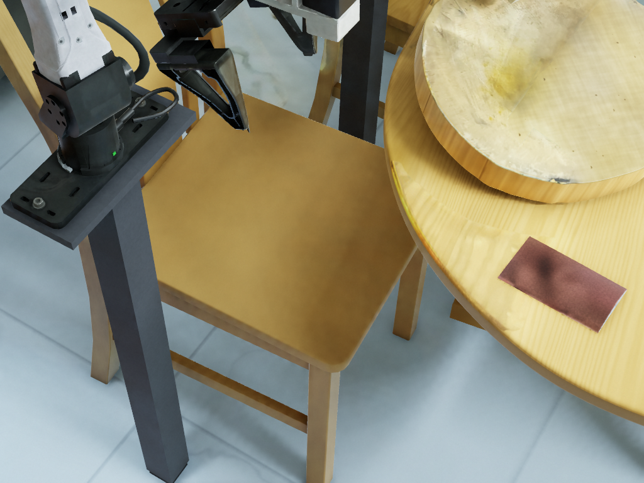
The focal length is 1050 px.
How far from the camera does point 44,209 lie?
109.6cm

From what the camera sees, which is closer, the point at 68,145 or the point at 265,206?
the point at 68,145

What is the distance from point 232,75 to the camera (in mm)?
744

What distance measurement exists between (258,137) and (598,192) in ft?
2.17

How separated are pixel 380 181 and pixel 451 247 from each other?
50.4 centimetres

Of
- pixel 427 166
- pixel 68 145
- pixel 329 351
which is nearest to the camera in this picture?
pixel 68 145

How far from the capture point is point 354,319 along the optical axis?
4.750 ft

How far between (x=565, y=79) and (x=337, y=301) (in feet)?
1.54

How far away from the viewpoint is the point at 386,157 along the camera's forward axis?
1.21 metres

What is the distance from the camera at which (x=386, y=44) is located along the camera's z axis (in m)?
2.40

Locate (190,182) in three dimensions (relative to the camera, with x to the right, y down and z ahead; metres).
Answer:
(-0.199, -0.089, 1.592)

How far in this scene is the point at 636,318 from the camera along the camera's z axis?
1.06m

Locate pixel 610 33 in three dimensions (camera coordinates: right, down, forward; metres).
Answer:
(0.331, -0.239, 1.205)

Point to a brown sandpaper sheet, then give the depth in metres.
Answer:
(568, 286), 1.072 metres

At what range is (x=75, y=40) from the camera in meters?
0.99

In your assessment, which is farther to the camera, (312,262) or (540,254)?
(312,262)

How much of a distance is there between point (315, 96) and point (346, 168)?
0.53 metres

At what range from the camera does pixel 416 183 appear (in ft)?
3.82
